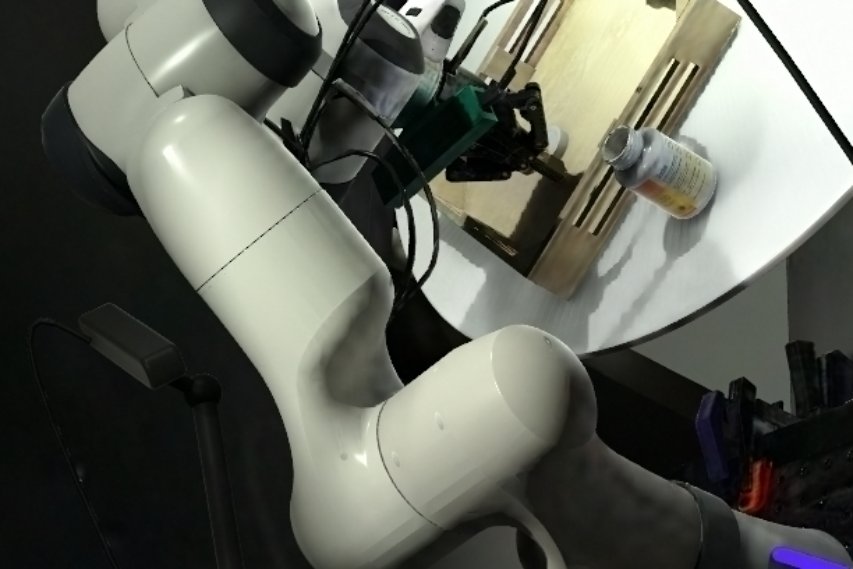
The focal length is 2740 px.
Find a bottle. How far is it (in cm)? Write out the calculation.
Position in the image: (669, 170)
Edge pixels: (606, 138), (709, 199)
Apparent size = √((709 - 606)² + (199 - 138)²) = 120 px
Real size ≈ 10.3 cm
Distance from the camera = focal length · real size / apparent size = 2740 · 10.3 / 120 = 235.2 cm
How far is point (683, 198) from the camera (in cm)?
234.5
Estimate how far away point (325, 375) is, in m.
1.824
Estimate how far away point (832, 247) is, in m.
3.924
